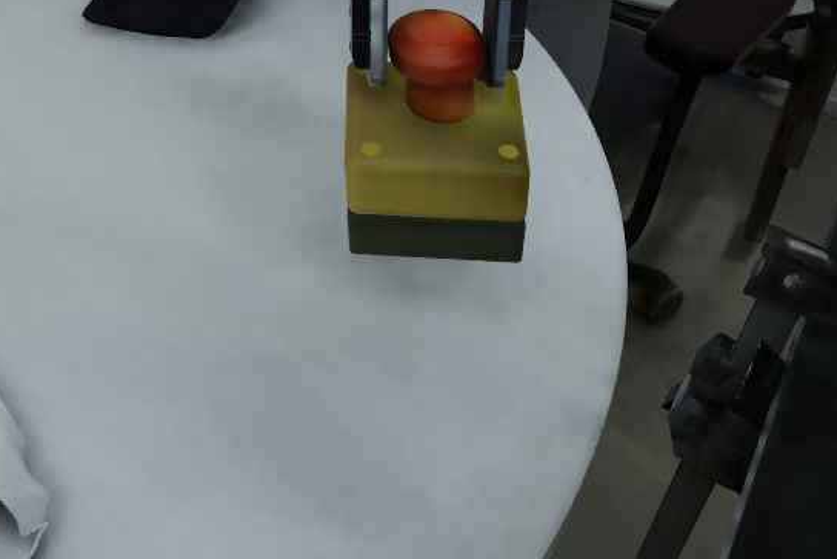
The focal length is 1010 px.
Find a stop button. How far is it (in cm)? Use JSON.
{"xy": [439, 153], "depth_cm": 39.8}
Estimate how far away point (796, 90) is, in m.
1.506
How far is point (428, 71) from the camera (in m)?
0.387
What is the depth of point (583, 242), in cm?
59.0
